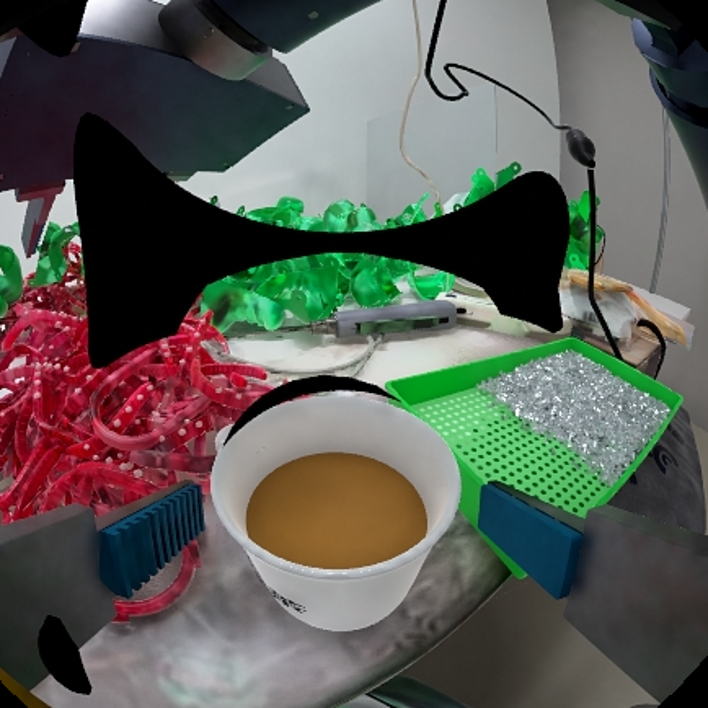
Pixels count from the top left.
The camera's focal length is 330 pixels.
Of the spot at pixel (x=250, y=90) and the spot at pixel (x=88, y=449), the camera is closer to the spot at pixel (x=250, y=90).
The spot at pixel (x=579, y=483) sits 153 mm from the camera.
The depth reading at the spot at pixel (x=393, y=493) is 111 mm.
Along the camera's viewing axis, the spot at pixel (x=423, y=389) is 232 mm out.
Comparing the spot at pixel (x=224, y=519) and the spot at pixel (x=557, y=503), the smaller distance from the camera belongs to the spot at pixel (x=224, y=519).
